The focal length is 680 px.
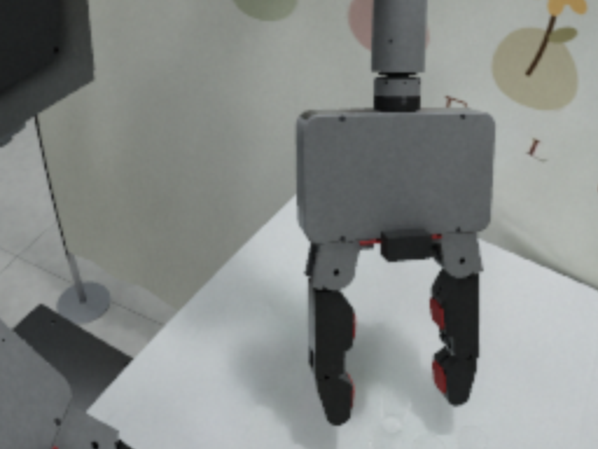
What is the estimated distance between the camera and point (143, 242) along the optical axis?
1518 mm

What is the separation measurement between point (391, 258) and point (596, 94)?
395 mm

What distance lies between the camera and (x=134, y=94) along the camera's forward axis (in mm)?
1274

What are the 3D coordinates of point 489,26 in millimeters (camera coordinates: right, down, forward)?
(236, -259, 832)

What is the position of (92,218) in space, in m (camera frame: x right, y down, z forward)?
(-0.494, -0.020, 1.580)

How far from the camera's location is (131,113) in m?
1.307

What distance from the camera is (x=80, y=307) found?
72.63 inches

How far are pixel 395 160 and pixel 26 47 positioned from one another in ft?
1.143

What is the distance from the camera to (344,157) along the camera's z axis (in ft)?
1.908

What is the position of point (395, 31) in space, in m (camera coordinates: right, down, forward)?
(0.077, -0.164, 0.560)

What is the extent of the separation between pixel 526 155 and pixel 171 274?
0.886 m

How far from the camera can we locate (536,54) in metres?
0.814

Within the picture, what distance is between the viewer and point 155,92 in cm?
123.0

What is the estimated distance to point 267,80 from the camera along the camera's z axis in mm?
1076

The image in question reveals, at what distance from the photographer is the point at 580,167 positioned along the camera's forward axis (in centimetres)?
83.2
